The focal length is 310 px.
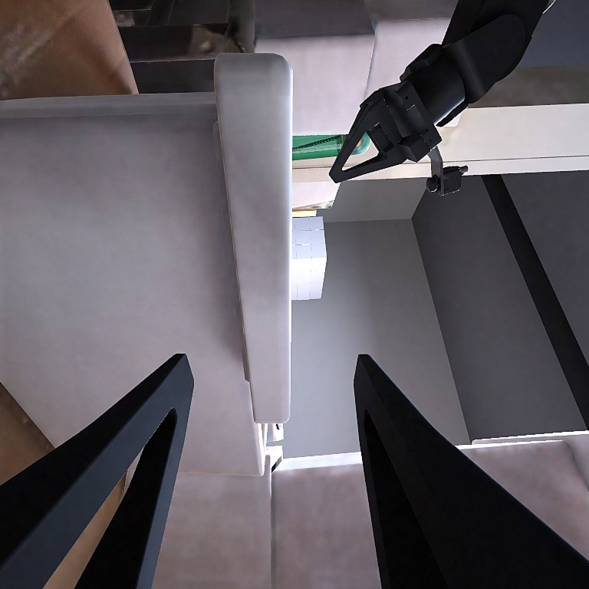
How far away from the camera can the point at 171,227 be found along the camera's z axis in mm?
125

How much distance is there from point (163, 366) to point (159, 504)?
0.033 meters

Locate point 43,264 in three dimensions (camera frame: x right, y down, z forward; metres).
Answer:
(-0.111, -0.013, 0.136)

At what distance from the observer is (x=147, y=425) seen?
0.223 ft

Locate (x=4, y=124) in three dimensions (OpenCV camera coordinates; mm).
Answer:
(-99, -58, 106)

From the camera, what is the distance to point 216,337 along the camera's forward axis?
0.159 metres

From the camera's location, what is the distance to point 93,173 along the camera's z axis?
0.113 m

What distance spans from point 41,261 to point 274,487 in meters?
0.300

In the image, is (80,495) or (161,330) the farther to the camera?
(161,330)

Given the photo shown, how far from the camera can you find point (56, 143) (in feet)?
0.354

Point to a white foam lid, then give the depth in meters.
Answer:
[259, 120], 0.073 meters

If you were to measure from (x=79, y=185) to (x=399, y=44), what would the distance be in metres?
0.549

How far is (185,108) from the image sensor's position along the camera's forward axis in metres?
0.104

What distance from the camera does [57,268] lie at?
138mm

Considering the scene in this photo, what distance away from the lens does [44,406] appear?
0.650 ft

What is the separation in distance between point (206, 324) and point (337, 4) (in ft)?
2.008

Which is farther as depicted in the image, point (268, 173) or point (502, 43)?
point (502, 43)

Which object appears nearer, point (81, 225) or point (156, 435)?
point (156, 435)
